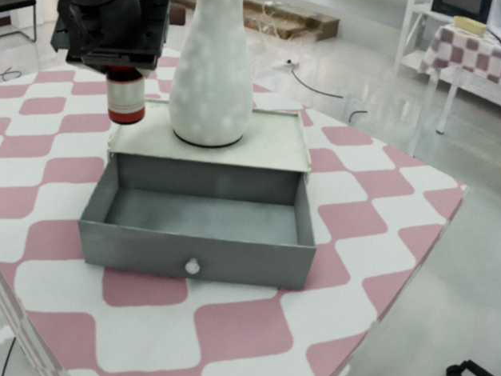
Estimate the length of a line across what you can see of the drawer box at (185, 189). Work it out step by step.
Real span ≈ 24.2 cm
Opposite edges: (97, 182), (309, 201)
Apparent span = √((309 - 97)² + (201 - 182)²) = 213 px
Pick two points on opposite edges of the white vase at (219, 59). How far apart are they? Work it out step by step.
Real span ≈ 8.1 cm
Opposite edges: (179, 58), (249, 60)
Apparent span = √((249 - 179)² + (60 - 58)²) = 70 px
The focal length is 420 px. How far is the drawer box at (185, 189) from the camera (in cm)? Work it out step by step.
Depth = focal length × real span / apparent span = 420 × 24.2 / 213 = 47.7 cm
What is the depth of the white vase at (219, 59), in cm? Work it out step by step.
Depth = focal length × real span / apparent span = 420 × 8.1 / 70 = 48.6 cm
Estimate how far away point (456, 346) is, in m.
1.12
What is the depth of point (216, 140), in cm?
49.4
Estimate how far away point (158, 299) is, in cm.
39.1
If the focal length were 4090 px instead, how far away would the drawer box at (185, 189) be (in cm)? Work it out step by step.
Depth = focal length × real span / apparent span = 4090 × 24.2 / 213 = 464.7 cm
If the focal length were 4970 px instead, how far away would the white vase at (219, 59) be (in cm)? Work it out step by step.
Depth = focal length × real span / apparent span = 4970 × 8.1 / 70 = 575.1 cm
